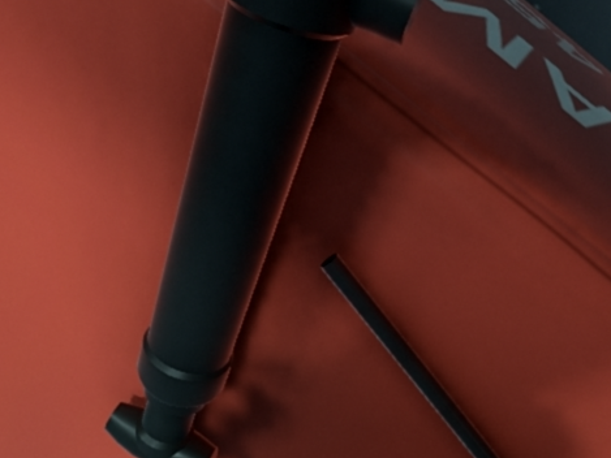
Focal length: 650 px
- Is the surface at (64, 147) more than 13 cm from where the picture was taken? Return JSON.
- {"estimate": true}
